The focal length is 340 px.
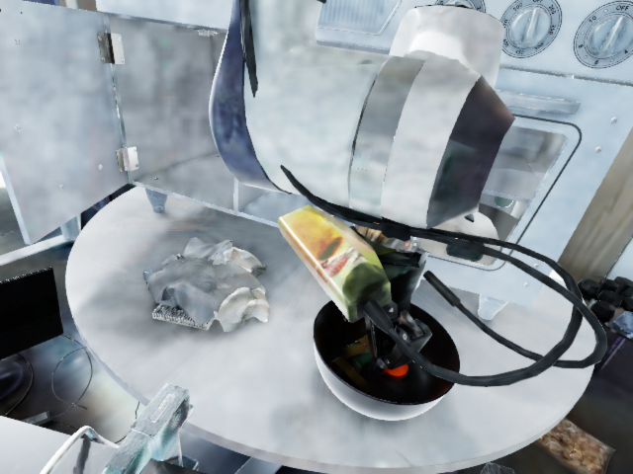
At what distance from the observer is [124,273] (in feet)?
1.798

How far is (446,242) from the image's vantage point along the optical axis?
7.99 inches

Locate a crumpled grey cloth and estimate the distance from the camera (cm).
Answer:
[202, 271], 46.7 cm

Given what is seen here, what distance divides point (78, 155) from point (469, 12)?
57.9 centimetres

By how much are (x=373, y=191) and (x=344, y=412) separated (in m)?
0.299

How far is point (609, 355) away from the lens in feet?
4.684

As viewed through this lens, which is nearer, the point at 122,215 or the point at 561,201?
the point at 561,201

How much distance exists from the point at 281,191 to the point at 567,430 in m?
1.499

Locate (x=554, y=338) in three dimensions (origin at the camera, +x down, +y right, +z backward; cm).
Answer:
(16.0, 37.6, -54.0)

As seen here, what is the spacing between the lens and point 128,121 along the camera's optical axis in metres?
0.642

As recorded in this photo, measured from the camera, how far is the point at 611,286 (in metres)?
1.366

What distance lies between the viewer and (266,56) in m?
0.192

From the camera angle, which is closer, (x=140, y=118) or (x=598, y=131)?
(x=598, y=131)

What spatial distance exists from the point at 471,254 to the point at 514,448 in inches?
10.18

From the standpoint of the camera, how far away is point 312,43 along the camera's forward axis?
20.7 cm

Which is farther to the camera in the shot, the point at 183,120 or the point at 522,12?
the point at 183,120

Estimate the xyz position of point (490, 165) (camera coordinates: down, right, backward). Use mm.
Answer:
(-37, 89, -175)

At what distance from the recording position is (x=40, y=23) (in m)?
0.441
